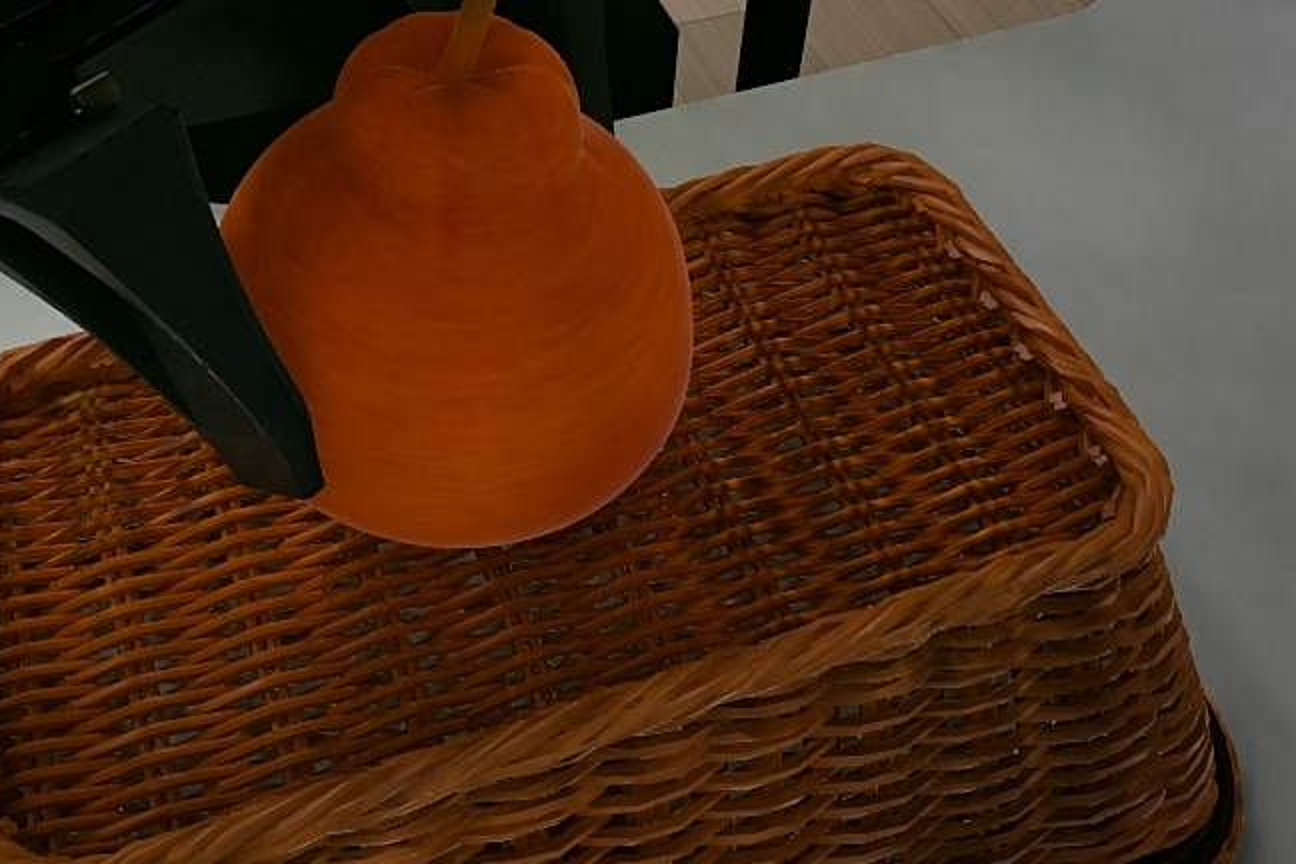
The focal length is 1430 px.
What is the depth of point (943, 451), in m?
0.292
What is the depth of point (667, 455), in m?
0.291
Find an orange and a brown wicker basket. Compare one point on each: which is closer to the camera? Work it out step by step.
Orange: pixel (477, 347), depth ≈ 21.7 cm
Brown wicker basket: pixel (925, 291), depth ≈ 32.0 cm
Depths: 21.7 < 32.0
Answer: orange
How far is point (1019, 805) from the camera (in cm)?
29.1
